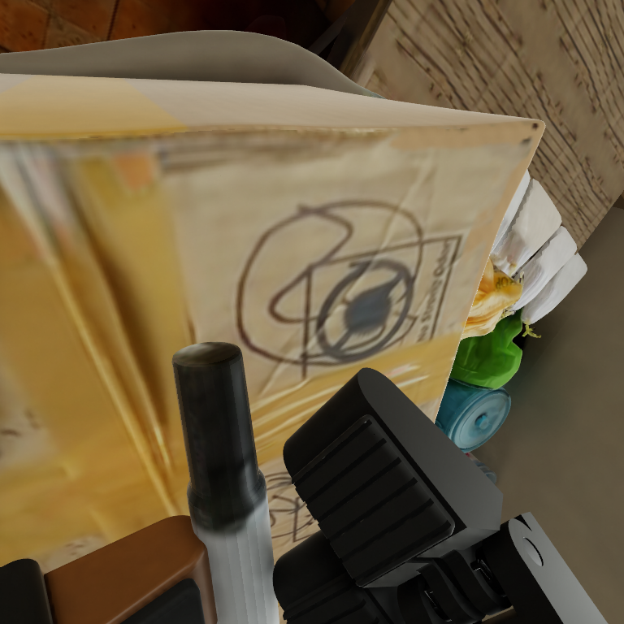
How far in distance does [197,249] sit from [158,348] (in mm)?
32

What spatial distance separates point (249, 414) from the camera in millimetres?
74

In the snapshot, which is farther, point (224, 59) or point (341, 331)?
point (224, 59)

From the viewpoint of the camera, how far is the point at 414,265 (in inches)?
5.64

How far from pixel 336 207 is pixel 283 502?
0.534 ft

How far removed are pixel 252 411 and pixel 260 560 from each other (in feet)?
0.215

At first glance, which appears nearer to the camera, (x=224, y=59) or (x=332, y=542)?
(x=332, y=542)

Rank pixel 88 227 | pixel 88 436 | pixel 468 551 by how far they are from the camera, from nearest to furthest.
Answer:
pixel 468 551 < pixel 88 227 < pixel 88 436

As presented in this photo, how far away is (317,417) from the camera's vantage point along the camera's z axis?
6.9 centimetres

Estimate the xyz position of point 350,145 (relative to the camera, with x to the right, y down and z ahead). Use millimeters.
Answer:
(11, -46, 104)

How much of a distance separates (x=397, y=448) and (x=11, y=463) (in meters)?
0.113

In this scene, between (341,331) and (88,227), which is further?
(341,331)

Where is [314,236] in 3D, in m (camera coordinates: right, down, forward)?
(0.001, -0.023, 0.113)

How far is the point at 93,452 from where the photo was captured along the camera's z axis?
11.7 cm

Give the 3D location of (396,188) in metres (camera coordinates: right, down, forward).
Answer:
(0.027, -0.039, 0.119)

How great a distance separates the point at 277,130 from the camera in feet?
0.306

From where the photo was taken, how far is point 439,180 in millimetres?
125

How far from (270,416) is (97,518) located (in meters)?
0.070

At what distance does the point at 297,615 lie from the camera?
0.077 meters

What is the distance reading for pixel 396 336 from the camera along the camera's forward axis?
162 millimetres

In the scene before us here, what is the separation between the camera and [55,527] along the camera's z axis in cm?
12.7

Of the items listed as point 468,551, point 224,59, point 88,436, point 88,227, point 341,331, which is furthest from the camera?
point 224,59

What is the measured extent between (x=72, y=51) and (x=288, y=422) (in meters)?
0.262
